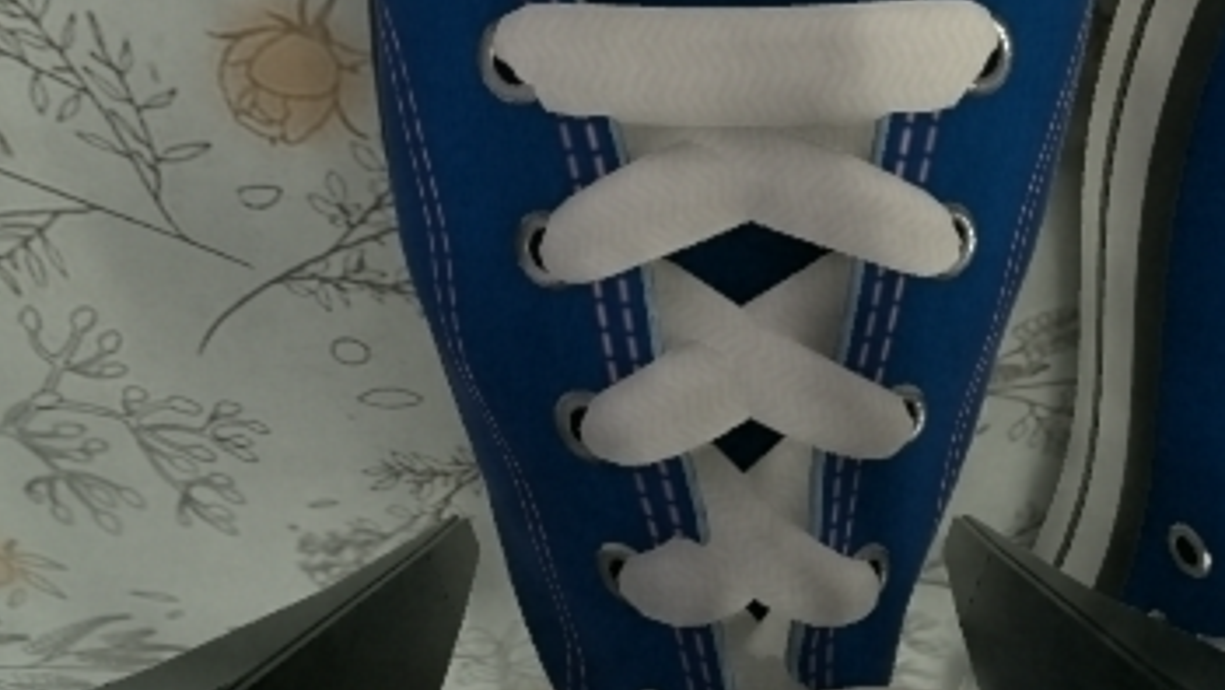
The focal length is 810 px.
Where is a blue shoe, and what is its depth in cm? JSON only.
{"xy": [803, 106], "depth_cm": 7.4}
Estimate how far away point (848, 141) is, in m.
0.077
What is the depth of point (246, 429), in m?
0.151
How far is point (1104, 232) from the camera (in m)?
0.120
